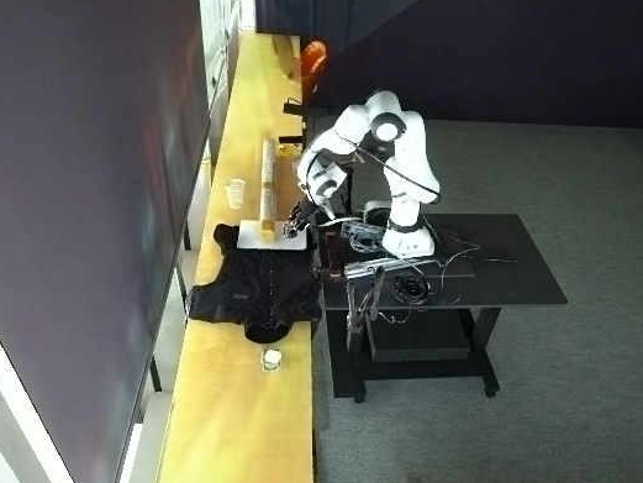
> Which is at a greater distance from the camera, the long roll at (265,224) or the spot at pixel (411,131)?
the long roll at (265,224)
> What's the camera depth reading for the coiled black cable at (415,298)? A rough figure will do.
~2.1 m
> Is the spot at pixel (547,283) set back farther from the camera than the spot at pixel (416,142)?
yes
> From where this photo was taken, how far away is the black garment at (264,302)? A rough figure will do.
~2.1 m
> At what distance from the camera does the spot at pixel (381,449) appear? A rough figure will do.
~2.4 m
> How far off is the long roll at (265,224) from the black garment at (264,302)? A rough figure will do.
~0.4 m
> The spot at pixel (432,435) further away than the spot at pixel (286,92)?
no
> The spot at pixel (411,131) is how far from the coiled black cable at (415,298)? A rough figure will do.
~0.6 m
